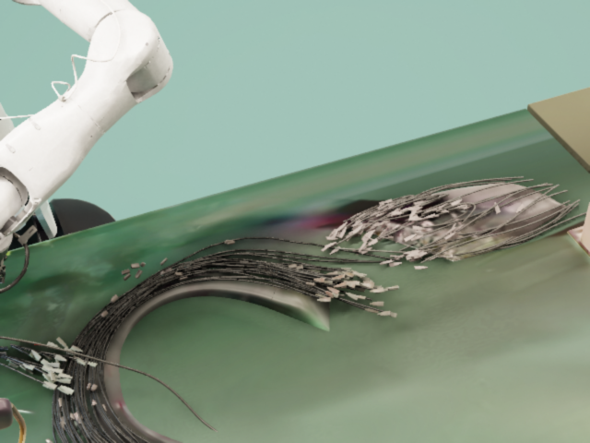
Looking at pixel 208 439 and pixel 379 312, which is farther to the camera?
pixel 379 312

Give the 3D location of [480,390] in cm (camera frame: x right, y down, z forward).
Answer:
(29.7, 27.0, 130.1)

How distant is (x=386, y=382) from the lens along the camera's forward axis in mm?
1323

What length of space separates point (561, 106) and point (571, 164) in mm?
201

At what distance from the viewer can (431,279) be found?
148.1 cm

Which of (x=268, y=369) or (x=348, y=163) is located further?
(x=348, y=163)

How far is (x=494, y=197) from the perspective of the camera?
60.86 inches

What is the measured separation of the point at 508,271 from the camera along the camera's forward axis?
148.3cm

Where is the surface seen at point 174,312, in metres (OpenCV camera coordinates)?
(-0.216, 0.163, 1.460)

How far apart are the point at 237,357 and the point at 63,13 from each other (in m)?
0.624

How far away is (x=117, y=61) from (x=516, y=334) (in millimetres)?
786

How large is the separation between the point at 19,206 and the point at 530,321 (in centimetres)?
85.6

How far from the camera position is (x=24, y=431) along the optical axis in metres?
1.022

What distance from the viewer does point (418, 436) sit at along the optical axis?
1248 mm

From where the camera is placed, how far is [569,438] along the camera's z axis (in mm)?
1229

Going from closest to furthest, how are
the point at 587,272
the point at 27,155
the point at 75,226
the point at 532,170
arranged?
1. the point at 27,155
2. the point at 587,272
3. the point at 532,170
4. the point at 75,226

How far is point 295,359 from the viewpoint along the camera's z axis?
4.489ft

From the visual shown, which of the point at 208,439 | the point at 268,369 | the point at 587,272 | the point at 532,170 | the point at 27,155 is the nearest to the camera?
the point at 27,155

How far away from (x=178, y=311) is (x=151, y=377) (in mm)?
184

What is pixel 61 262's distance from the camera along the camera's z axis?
1567 millimetres

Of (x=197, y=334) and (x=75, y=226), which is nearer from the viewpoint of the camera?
(x=197, y=334)

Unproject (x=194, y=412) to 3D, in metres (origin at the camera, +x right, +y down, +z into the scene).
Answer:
(-0.159, 0.302, 1.292)

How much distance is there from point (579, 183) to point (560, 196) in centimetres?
5.8
